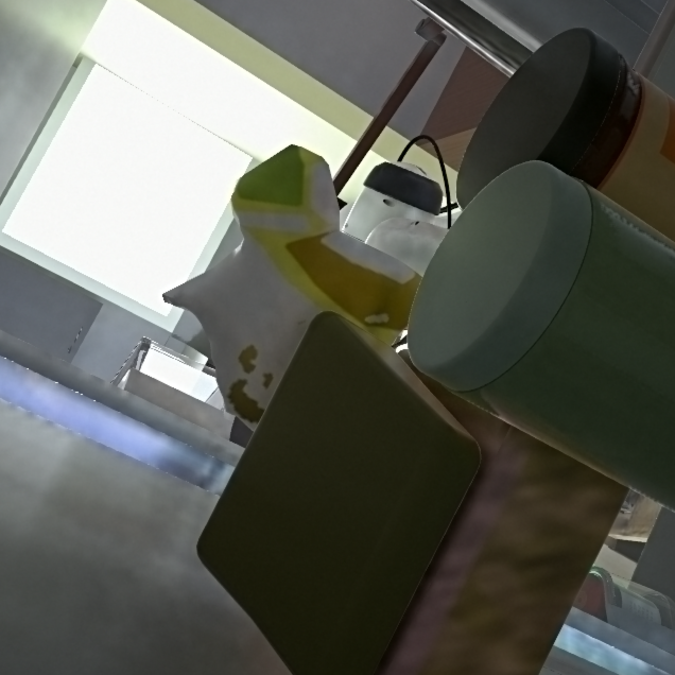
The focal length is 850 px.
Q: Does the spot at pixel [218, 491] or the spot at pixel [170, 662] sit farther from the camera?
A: spot at pixel [218, 491]
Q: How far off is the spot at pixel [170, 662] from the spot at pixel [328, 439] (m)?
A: 0.094
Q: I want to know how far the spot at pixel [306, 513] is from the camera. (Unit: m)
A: 0.311
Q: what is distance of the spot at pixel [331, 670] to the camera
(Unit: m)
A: 0.269
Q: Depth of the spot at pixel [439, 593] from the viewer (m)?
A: 0.271
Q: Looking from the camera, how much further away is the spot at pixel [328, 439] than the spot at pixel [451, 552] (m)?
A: 0.048
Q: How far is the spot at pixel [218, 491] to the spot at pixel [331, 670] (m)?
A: 0.378
